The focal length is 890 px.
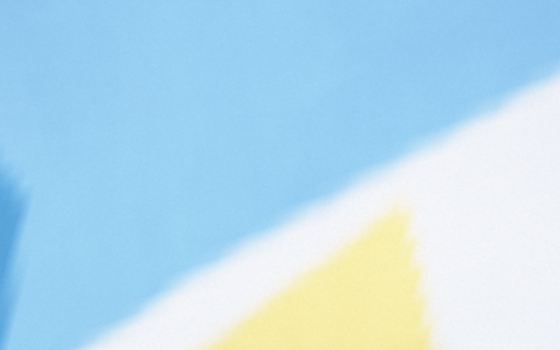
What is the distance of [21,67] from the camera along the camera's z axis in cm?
22.7

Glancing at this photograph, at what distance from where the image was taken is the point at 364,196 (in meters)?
0.224

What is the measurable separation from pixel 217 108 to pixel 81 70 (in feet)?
0.120

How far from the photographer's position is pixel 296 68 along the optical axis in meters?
0.224

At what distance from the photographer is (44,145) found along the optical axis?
0.228m

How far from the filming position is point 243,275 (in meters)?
0.226

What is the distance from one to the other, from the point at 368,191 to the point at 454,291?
0.033m

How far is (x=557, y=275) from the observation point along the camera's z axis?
0.222 metres

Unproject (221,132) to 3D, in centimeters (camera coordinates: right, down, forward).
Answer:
(-1.5, -1.1, 22.5)

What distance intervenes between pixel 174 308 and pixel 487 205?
0.084 m

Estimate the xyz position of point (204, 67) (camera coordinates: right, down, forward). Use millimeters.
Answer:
(-19, -27, 225)

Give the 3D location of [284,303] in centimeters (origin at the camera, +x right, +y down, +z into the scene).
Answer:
(0.1, 3.3, 22.6)

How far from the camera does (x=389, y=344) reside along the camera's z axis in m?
0.225

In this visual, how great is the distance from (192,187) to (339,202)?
1.48 inches

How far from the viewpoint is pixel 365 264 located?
0.736ft

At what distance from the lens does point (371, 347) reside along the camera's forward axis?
22.5 cm

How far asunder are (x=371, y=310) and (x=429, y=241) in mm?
23
